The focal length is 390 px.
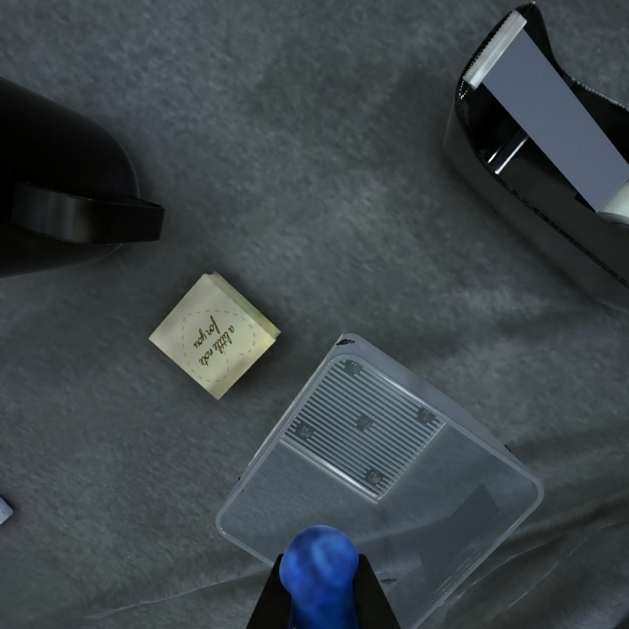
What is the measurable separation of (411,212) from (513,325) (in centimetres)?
8.4

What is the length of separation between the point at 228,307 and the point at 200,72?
12.3 centimetres

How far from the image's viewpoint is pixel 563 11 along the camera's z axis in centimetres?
18.3

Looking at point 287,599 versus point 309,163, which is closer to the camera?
point 287,599

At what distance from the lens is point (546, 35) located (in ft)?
0.456

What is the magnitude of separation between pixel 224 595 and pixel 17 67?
1.120 feet

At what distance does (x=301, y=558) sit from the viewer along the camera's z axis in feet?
0.299

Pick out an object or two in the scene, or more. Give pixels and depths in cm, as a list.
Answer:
- cream square block (224, 345): 20.9 cm
- clear container (396, 448): 23.2 cm
- black tape dispenser (547, 178): 15.8 cm

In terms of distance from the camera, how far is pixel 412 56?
0.628ft

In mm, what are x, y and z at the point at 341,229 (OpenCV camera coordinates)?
(15, -46, 212)

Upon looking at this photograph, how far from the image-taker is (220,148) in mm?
210

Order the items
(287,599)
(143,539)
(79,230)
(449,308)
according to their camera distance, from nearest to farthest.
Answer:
(287,599) < (79,230) < (449,308) < (143,539)

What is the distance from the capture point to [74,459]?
26.3 centimetres

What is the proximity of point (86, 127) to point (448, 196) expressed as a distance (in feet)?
0.579

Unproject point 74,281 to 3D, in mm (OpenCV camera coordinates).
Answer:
(-142, -20, 233)

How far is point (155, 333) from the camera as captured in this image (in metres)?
0.211

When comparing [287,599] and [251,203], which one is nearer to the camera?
[287,599]

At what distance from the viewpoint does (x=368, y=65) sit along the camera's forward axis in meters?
0.195
